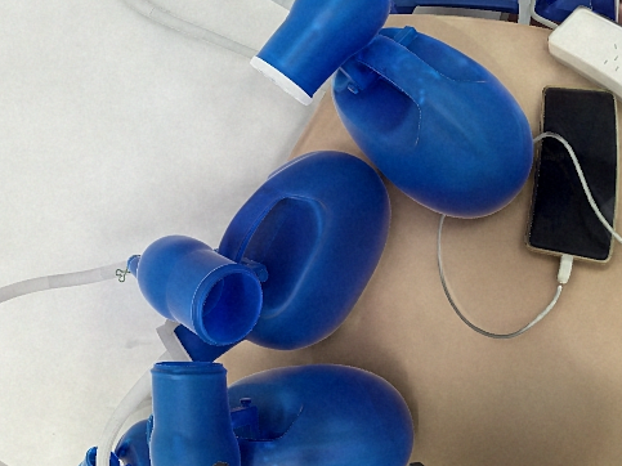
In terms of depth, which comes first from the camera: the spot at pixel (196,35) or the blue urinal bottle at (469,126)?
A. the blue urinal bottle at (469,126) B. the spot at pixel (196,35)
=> A.
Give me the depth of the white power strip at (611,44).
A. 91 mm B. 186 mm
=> B.
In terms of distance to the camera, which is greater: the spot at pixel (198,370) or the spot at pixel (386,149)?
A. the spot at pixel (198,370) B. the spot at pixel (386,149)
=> B.
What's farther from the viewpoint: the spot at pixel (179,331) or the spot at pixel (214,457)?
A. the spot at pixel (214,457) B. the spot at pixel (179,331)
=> B.
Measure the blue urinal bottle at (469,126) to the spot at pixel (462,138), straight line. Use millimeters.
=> 10 mm.
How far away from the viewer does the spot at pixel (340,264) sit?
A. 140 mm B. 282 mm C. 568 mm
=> B.
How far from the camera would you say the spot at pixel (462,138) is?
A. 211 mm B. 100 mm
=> A.
